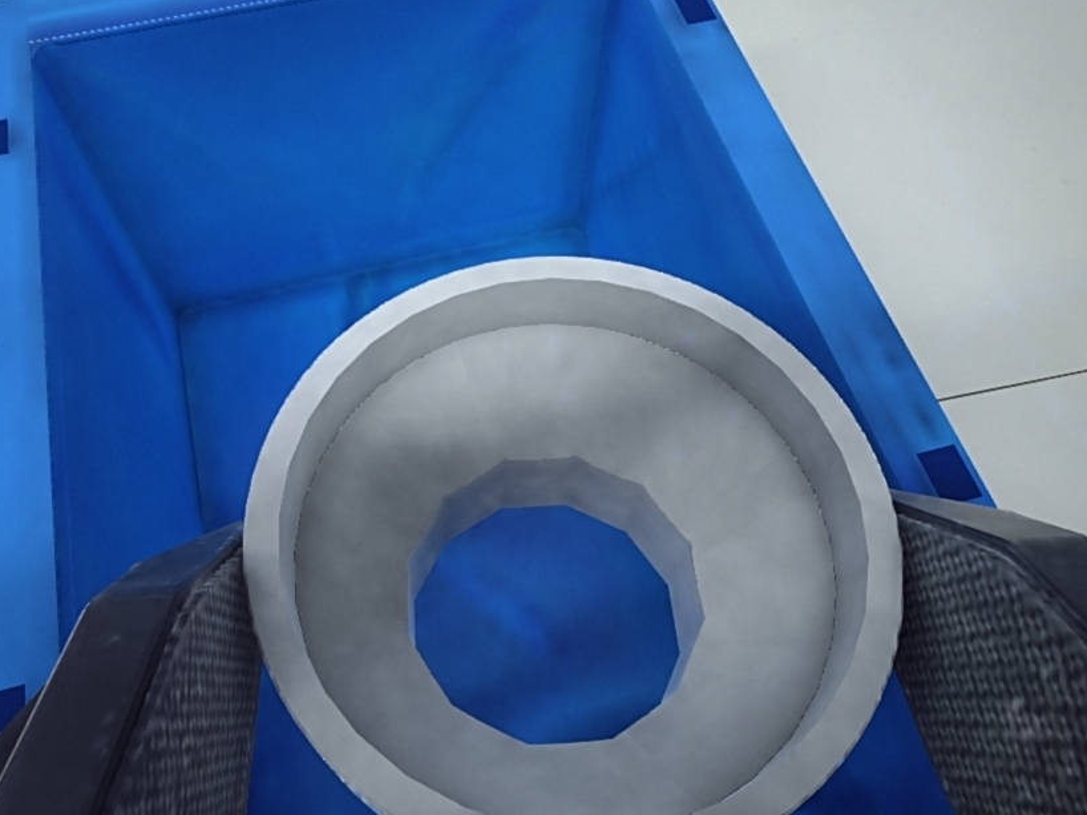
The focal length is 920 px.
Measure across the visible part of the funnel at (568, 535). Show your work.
True span: about 6.3 cm
Opposite edges: (243, 535), (899, 535)
Span in pixels = 899 - 243 = 656 px
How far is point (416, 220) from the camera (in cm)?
20.9
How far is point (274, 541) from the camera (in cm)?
8.8
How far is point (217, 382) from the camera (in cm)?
20.5
